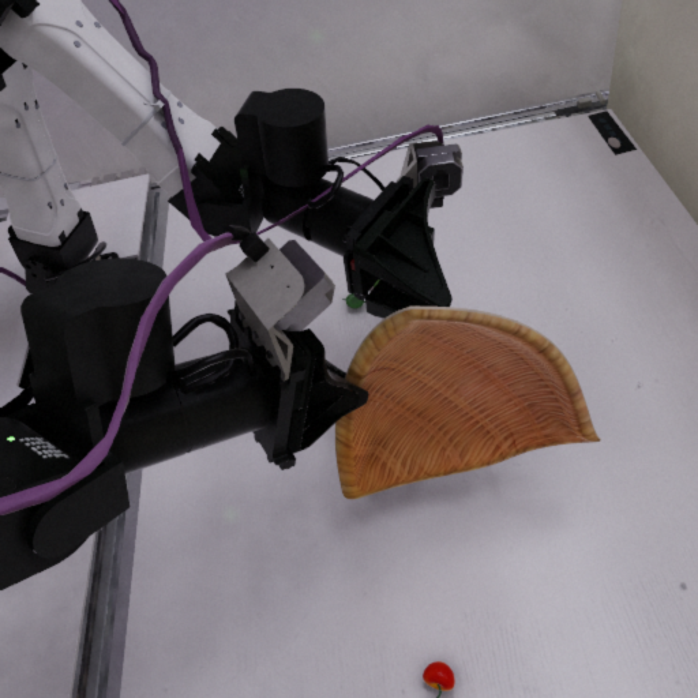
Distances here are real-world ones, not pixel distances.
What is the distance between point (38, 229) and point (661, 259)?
2.354 feet

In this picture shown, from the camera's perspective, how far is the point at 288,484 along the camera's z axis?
65.2 cm

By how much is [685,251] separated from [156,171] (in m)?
0.620

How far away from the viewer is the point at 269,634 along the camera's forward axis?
56.0 centimetres

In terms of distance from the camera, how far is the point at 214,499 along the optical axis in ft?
2.142

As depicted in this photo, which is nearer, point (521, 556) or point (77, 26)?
point (77, 26)

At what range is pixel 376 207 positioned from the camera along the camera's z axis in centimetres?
53.5

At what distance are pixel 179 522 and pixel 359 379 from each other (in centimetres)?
27.5

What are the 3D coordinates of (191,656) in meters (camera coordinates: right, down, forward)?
(-0.137, 0.267, 0.558)

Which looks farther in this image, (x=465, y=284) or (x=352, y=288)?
(x=465, y=284)

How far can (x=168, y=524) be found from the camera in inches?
25.29

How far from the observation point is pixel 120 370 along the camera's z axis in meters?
0.342

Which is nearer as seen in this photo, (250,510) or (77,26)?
(77,26)

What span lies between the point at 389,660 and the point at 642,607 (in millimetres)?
215

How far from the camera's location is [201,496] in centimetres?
65.7

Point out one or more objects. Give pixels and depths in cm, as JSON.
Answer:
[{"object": "red cherry", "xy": [431, 675], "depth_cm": 50.5}, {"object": "triangular dish", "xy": [460, 366], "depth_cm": 52.4}]

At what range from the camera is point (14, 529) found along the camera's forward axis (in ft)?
1.009

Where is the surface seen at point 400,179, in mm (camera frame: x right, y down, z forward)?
(44, -145, 551)
